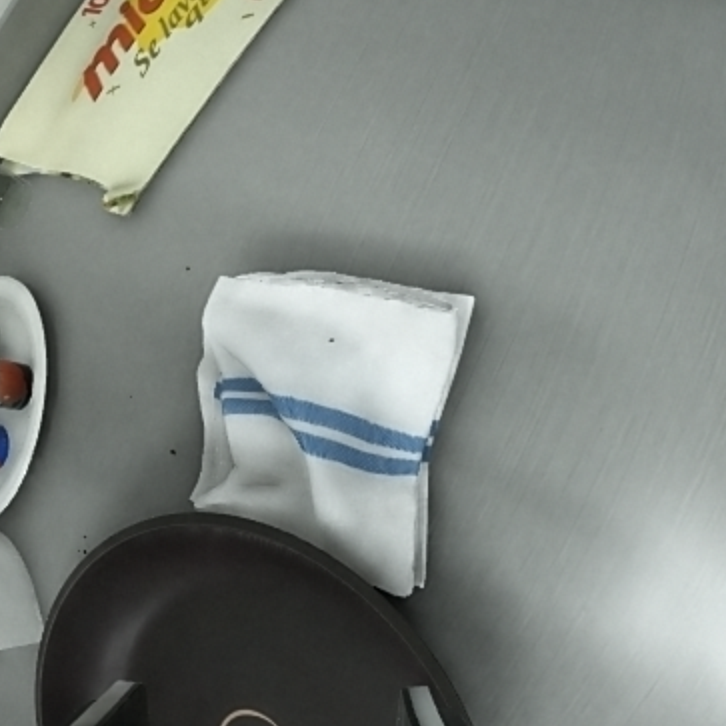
the spot at pixel [675, 625] depth value	236 millimeters
depth at the blue striped white cloth at [313, 463]	271 millimeters
depth at the spot at pixel [87, 177]	457 millimeters
deeper object, the spot at pixel [333, 659] vs the clear drinking glass at [7, 203]	the clear drinking glass at [7, 203]
the spot at pixel [151, 179] z distance from camera	426 millimeters
farther item, the spot at pixel [317, 321] vs the white plate at [19, 309]	the white plate at [19, 309]
